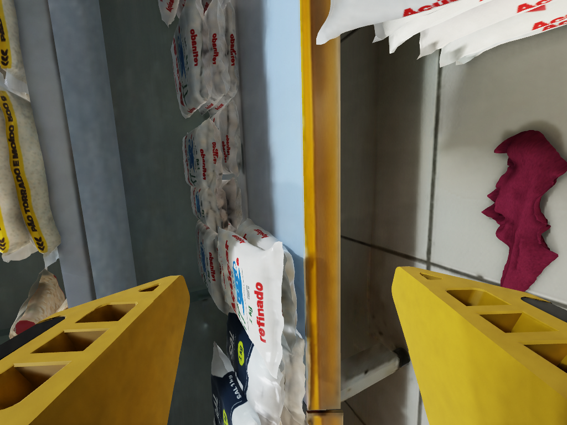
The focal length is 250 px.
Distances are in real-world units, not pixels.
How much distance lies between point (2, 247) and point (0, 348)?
280mm

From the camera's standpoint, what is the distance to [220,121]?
0.51 meters

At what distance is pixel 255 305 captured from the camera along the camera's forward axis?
0.31 m

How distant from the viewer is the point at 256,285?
301 mm

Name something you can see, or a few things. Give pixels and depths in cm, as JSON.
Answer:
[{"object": "dark magenta cloth", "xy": [534, 152], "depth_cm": 26.1}]

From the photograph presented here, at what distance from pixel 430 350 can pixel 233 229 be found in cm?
51.3

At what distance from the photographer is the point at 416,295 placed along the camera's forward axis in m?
0.08

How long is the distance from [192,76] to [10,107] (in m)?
0.30

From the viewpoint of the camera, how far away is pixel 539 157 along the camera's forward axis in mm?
260

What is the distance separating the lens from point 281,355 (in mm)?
296

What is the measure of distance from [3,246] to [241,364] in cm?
32.7

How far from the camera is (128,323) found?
6.0 centimetres

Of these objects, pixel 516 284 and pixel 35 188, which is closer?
pixel 35 188

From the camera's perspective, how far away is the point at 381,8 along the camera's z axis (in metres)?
0.18

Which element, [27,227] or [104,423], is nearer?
[104,423]

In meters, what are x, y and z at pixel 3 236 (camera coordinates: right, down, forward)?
(-0.270, 0.023, 0.236)

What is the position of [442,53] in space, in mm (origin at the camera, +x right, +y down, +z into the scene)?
(192, -192, 298)
